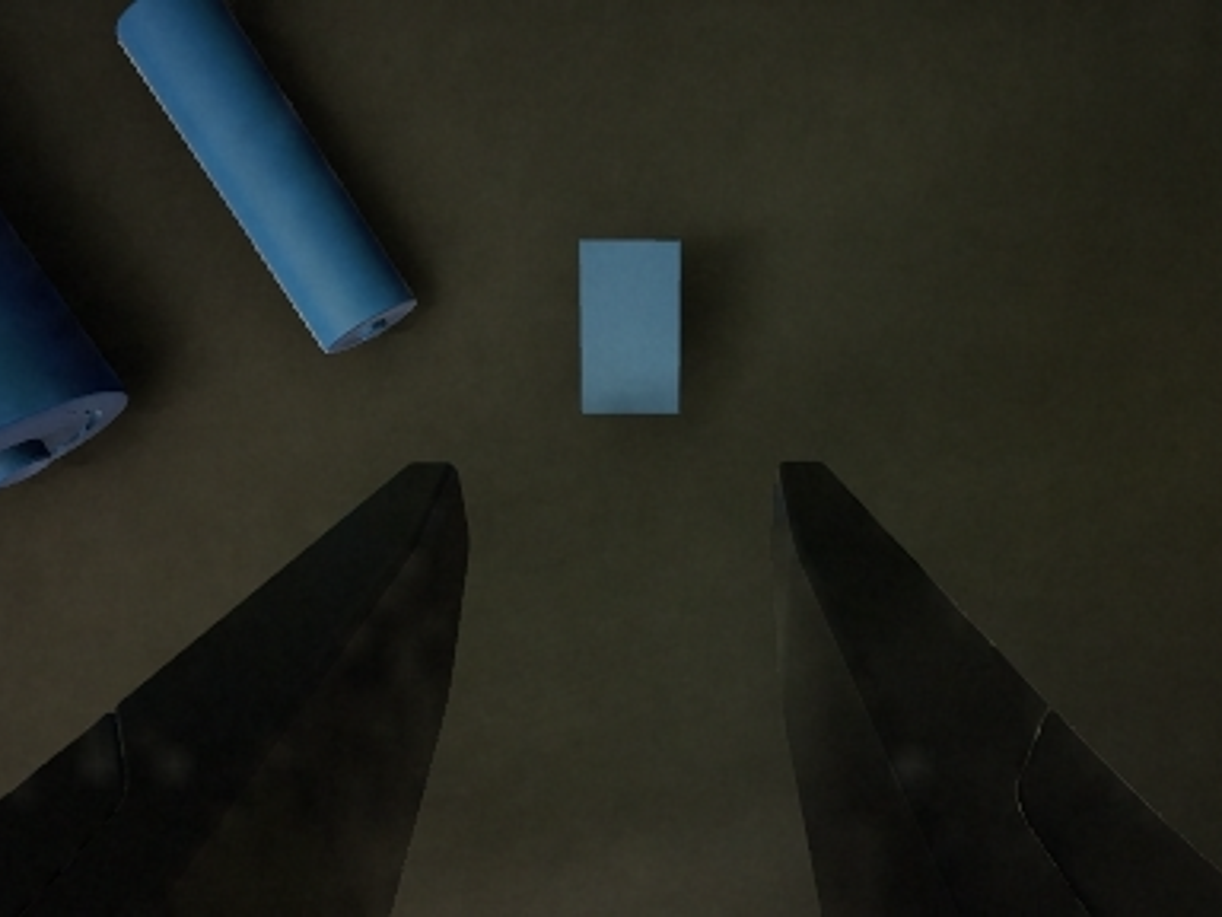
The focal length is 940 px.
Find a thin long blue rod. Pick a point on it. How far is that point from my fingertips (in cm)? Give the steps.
Where the fingertips would meet: at (619, 506), depth ≈ 8.9 cm
Thin long blue rod: at (358, 288), depth ≈ 12.7 cm
Ahead = object depth − fingertip depth = 12.7 − 8.9 = 3.8 cm
Right of the fingertips ≈ -3.8 cm
Down from the fingertips ≈ -2.8 cm
Straight-line distance = √(ahead² + right² + down²) = √(3.8² + (-3.8)² + (-2.8)²) = 6.1 cm
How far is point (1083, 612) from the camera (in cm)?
14.8
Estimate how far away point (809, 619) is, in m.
0.068
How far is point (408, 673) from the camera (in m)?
0.072
